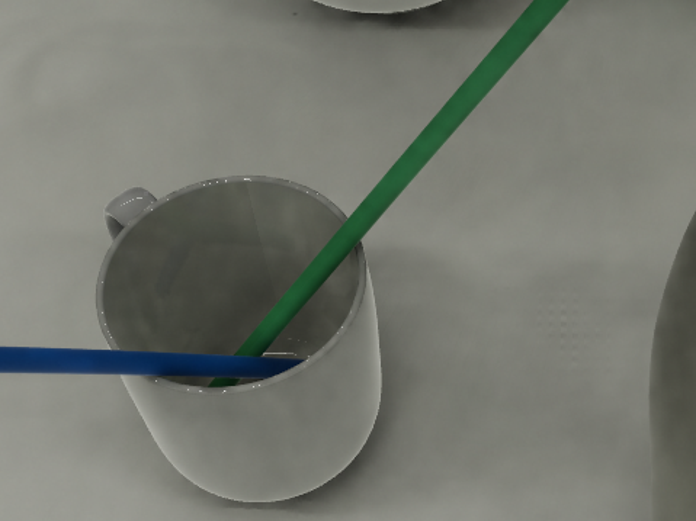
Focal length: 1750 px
Q: i need the depth for point column 510, row 173
A: Approximately 71.8 centimetres
Q: Who is nearer to the camera, the blue straw @ column 87, row 363 or point column 507, row 349?
A: The blue straw @ column 87, row 363
Q: What's the camera's distance to point column 326, row 106?
A: Approximately 75.6 centimetres
Q: Does point column 162, row 437 appear deeper in the image than point column 388, row 292?
A: No
Q: How far would I have to move to get from the blue straw @ column 87, row 363 to point column 150, row 473 in a straight line?
A: Approximately 14.1 centimetres
Q: Depth estimate for point column 150, row 473, please.
A: Approximately 65.4 centimetres
Q: What distance is point column 551, row 444 from the camera at?
A: Approximately 63.7 centimetres
Q: how far apart point column 507, row 349 and point column 326, row 106
A: Approximately 15.2 centimetres
